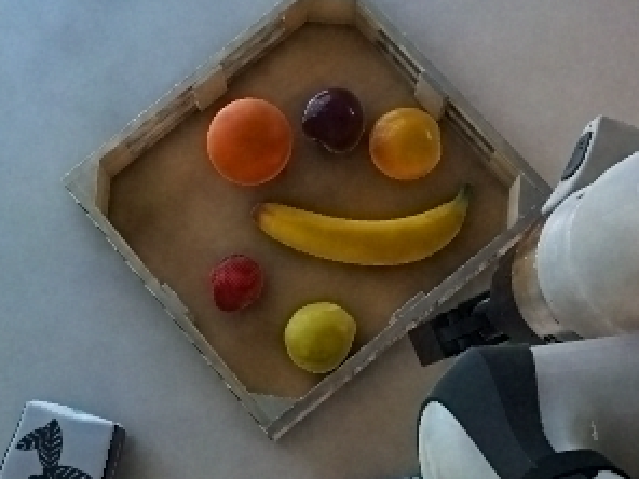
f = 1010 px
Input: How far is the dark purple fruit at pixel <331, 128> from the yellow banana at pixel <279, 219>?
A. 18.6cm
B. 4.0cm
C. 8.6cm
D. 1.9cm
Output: C. 8.6cm
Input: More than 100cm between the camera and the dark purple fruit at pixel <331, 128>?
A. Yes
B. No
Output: B. No
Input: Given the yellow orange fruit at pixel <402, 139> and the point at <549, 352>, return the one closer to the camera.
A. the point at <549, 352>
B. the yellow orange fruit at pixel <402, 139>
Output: A. the point at <549, 352>
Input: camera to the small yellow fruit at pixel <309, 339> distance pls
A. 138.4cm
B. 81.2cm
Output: B. 81.2cm
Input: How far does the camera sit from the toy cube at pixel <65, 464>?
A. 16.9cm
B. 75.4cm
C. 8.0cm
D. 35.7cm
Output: B. 75.4cm
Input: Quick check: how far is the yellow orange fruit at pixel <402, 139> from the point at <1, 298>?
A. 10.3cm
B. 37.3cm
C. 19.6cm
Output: B. 37.3cm
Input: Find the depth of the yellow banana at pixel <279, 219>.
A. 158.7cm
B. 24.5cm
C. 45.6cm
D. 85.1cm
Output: D. 85.1cm
